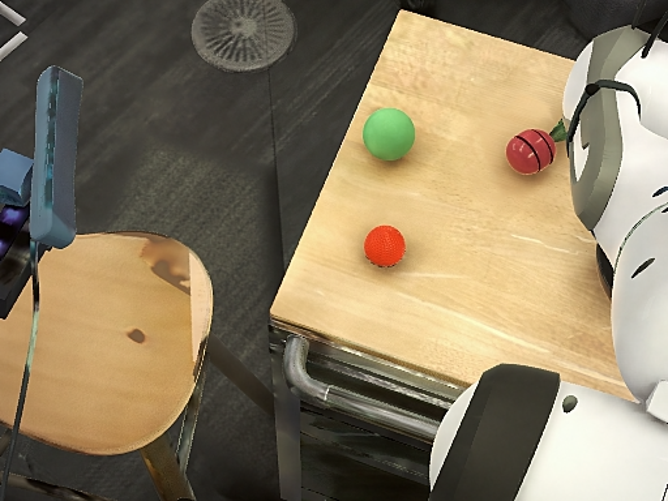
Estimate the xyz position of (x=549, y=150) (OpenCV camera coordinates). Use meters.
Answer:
(0.246, -0.114, 1.312)

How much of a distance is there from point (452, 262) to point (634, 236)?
0.638 meters

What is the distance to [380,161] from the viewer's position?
4.411ft

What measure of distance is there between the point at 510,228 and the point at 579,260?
8.5cm

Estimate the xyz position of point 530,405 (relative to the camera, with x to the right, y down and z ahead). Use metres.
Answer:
(0.097, 0.077, 0.570)

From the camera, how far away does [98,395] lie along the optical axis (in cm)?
127.6

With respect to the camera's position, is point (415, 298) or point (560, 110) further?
point (560, 110)

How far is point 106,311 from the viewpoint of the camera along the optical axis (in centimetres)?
132.4

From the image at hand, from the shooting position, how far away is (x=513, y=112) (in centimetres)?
138.0

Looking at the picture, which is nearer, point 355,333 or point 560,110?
point 355,333

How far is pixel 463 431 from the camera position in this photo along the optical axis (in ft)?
1.884

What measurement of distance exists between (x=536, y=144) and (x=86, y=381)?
0.572 metres

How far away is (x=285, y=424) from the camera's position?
155.2cm

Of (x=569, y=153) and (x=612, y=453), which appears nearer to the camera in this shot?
(x=612, y=453)

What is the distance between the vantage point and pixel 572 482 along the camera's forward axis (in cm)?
55.2

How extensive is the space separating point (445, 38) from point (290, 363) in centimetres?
46.5

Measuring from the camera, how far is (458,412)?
1.938 ft
